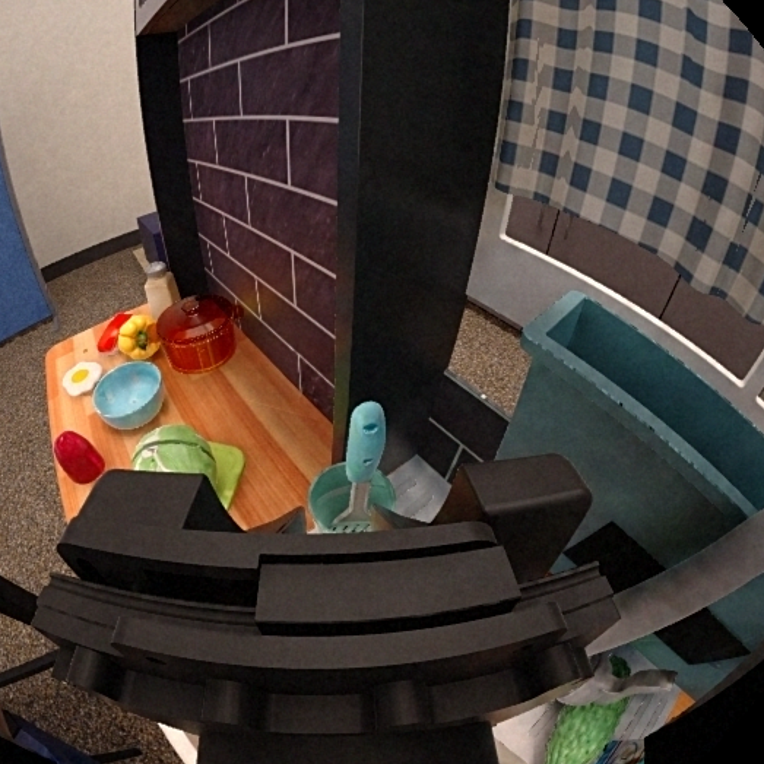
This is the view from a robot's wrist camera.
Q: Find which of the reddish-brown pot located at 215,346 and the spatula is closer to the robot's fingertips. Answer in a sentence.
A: Out of the reddish-brown pot located at 215,346 and the spatula, the TCP is closer to the spatula.
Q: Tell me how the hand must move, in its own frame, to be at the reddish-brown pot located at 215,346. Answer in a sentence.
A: In the end effector's own frame, reaching the reddish-brown pot located at 215,346 takes a move of 11.3 centimeters to the left, 1.5 centimeters down and 20.8 centimeters forward.
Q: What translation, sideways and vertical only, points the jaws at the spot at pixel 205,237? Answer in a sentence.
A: Along its own axes, the gripper should go toward the spot at pixel 205,237 by 14.5 centimeters to the left and 7.8 centimeters up.
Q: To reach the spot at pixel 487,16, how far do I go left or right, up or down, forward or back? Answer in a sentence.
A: Along the gripper's own axes, the spot at pixel 487,16 is offset from the fingertips by 5.8 centimeters to the right, 20.8 centimeters up and 3.4 centimeters forward.
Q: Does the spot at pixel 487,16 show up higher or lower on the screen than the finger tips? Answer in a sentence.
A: The spot at pixel 487,16 is higher in the photo.
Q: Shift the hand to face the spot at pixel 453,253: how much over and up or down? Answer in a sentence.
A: To center the spot at pixel 453,253 on the tool axis, the gripper moves 5.5 centimeters to the right and 10.1 centimeters up.
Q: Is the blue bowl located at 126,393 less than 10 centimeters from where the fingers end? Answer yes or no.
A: No.
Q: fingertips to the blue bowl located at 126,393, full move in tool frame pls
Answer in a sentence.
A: In the tool frame, the offset from the fingertips to the blue bowl located at 126,393 is 20.9 centimeters to the left, 4.9 centimeters down and 17.6 centimeters forward.
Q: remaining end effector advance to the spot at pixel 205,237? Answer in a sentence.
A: Only counting the approach direction, the spot at pixel 205,237 is forward of the fingertip plane by 31.1 centimeters.
